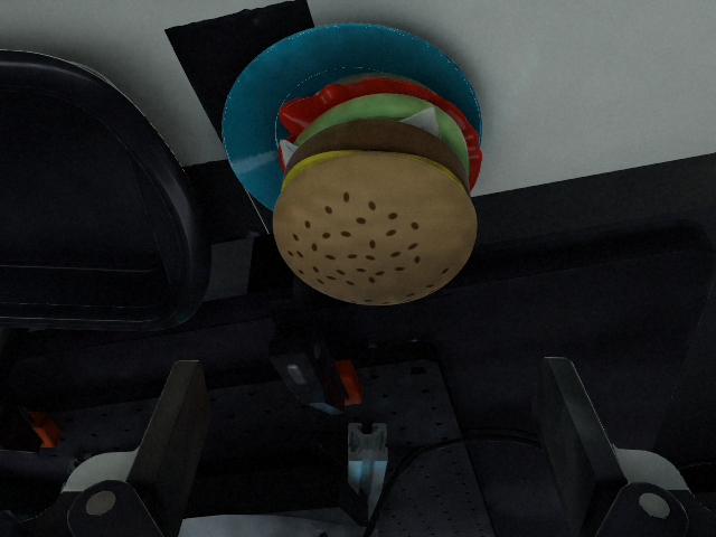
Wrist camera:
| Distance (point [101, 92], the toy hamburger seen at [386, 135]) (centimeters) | 9 |
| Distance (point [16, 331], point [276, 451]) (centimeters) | 19 |
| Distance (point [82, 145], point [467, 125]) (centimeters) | 15 |
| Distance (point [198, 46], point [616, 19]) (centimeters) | 14 |
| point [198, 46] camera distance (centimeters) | 19 |
